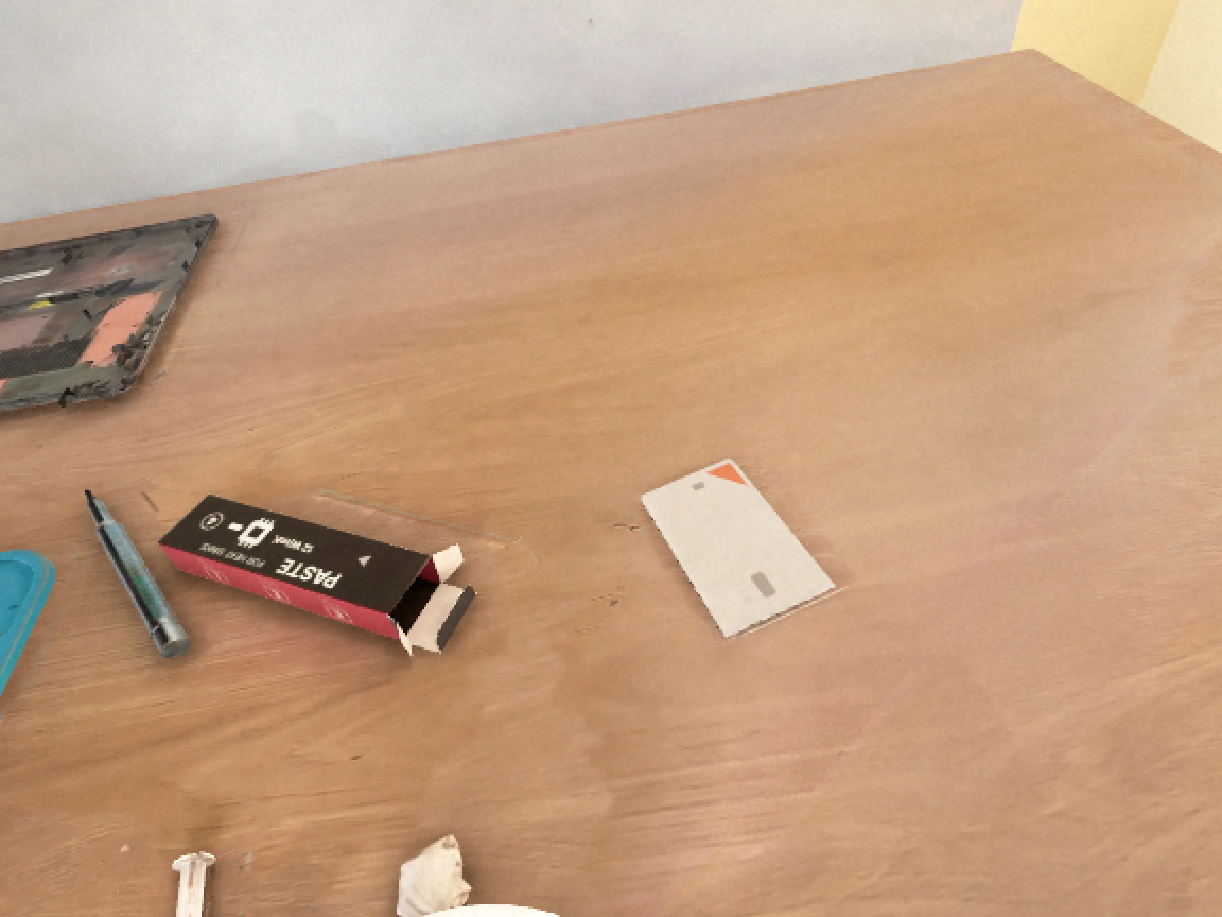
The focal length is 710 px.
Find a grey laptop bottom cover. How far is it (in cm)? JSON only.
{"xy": [49, 300], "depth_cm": 53.6}
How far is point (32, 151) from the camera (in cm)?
61.9
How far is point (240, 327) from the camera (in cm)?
49.6
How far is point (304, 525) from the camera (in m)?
0.34
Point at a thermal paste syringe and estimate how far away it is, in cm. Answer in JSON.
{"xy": [189, 862], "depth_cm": 24.8}
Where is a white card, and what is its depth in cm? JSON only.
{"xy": [699, 518], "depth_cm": 33.8}
